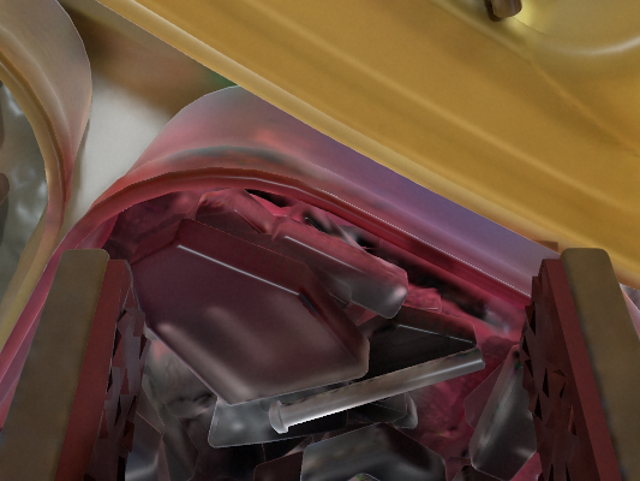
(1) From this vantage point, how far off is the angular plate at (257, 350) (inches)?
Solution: 7.0 inches.
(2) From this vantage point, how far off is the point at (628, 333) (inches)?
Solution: 3.5 inches.
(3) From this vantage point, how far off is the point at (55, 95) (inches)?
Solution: 6.3 inches.
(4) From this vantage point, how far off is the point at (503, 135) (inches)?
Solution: 4.9 inches.
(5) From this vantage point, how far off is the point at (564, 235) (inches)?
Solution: 4.3 inches.
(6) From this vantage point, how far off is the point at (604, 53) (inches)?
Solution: 6.6 inches.
